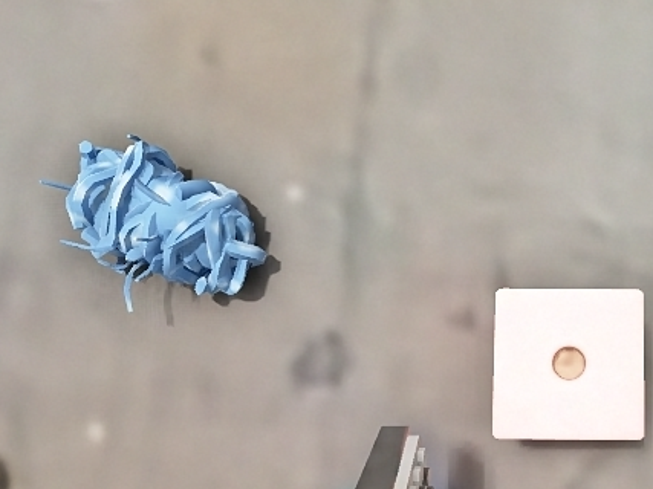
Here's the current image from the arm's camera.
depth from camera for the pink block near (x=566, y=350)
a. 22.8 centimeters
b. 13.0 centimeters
b. 13.0 centimeters
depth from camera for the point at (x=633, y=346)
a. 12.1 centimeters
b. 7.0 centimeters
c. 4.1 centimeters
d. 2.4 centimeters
a. 12.1 centimeters
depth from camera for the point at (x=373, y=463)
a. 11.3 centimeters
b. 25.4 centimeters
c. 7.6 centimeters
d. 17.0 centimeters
a. 11.3 centimeters
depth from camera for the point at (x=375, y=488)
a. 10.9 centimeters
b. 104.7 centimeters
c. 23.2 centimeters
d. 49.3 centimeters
a. 10.9 centimeters
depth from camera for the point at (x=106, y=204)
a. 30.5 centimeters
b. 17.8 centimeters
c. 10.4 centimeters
b. 17.8 centimeters
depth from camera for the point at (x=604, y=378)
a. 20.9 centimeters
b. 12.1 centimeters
b. 12.1 centimeters
